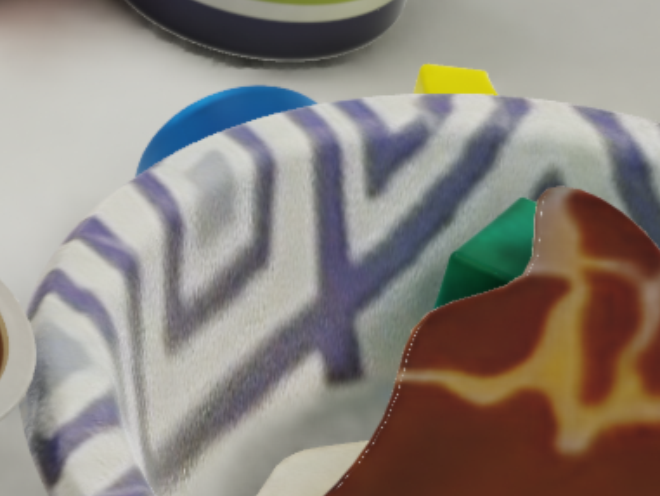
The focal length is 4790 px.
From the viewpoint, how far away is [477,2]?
76.4 centimetres

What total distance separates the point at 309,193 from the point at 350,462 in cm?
3.8

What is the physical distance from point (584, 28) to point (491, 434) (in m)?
0.16

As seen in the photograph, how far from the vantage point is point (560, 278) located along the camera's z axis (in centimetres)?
62.8

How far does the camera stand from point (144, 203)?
2.075 ft

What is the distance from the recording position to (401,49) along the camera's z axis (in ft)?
2.46

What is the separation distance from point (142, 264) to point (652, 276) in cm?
6.7

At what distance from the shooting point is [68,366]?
0.60 metres

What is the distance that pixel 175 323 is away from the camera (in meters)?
0.63

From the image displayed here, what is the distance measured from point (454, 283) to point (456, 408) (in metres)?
0.03

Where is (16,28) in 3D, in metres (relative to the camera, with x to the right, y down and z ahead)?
(-0.048, -0.033, 0.730)

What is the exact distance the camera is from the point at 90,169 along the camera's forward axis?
2.311 feet

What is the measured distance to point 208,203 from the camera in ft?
2.09

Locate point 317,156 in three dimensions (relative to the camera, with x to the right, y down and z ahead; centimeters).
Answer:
(-0.2, -1.2, 65.3)

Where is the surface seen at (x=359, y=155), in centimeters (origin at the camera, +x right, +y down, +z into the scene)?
(0.4, -1.3, 65.7)

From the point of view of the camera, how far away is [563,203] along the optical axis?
2.086 ft
